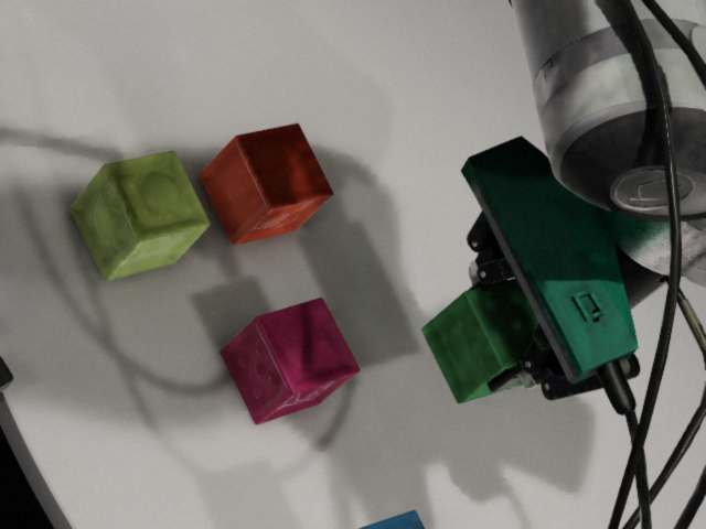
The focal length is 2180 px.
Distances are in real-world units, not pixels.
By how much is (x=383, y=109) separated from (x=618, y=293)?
0.413 metres

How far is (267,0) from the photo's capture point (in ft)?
4.995

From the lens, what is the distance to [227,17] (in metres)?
1.496

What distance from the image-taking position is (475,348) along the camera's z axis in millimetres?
1315

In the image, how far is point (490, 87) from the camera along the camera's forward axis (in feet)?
5.247

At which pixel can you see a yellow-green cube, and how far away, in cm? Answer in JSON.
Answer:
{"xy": [143, 223], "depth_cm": 131.1}

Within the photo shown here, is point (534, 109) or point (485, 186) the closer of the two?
point (485, 186)

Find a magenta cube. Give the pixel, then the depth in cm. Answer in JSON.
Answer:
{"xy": [276, 360], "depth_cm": 131.2}

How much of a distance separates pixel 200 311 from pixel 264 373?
6.6 cm

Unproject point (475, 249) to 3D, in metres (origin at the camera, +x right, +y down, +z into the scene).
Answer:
(0.074, -0.009, 1.311)

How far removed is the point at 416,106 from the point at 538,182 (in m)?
0.392

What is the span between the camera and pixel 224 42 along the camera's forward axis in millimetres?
1483

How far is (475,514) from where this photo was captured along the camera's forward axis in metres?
1.406

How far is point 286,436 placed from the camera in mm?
1356

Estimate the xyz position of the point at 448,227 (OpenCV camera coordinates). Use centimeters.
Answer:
(6.6, -2.6, 151.2)

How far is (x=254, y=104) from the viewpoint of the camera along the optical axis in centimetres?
147.1

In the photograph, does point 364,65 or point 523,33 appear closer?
point 523,33

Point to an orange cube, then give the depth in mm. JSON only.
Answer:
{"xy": [270, 196], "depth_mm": 1370}

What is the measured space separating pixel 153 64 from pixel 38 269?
0.631ft

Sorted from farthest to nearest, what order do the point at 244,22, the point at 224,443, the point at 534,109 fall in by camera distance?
1. the point at 534,109
2. the point at 244,22
3. the point at 224,443
